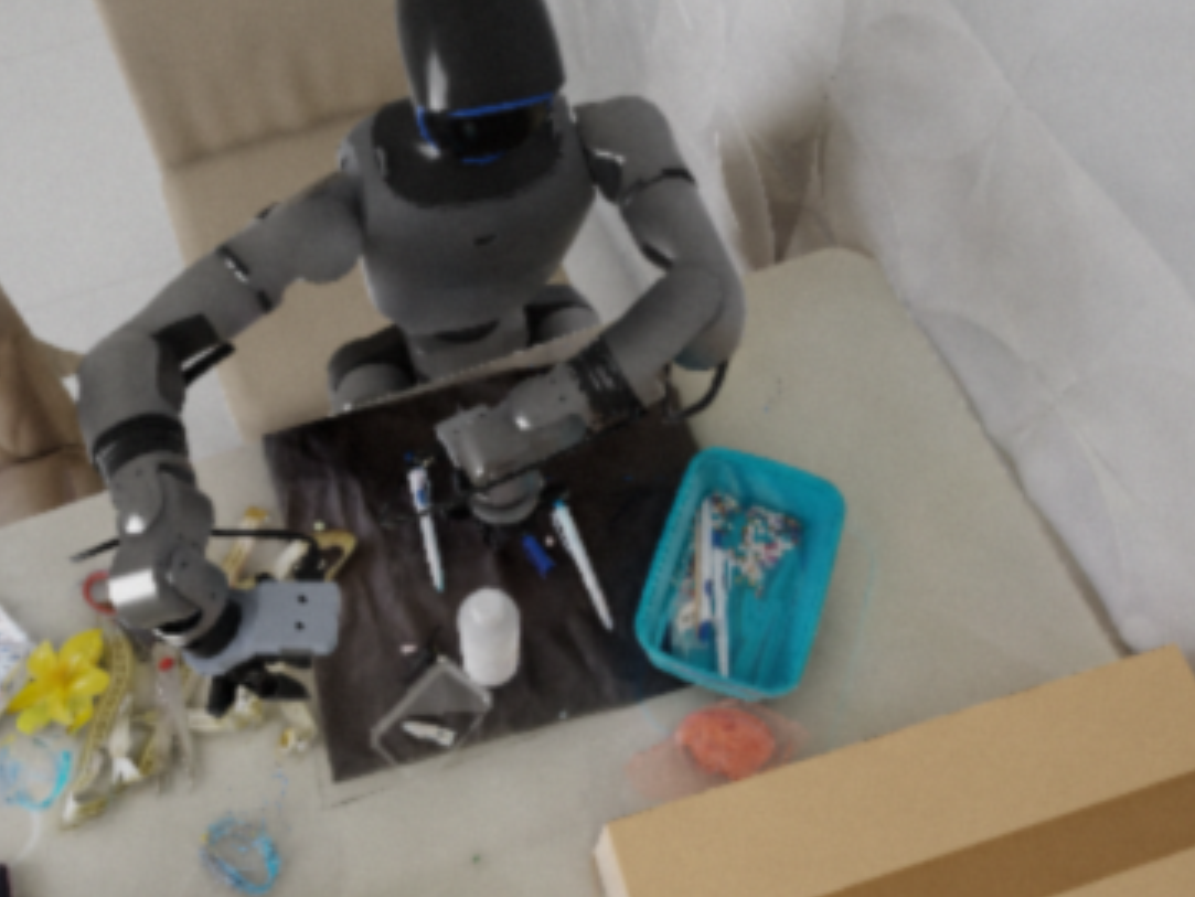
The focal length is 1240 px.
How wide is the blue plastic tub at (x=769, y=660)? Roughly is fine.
15 centimeters
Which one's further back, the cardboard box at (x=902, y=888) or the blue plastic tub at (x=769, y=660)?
the blue plastic tub
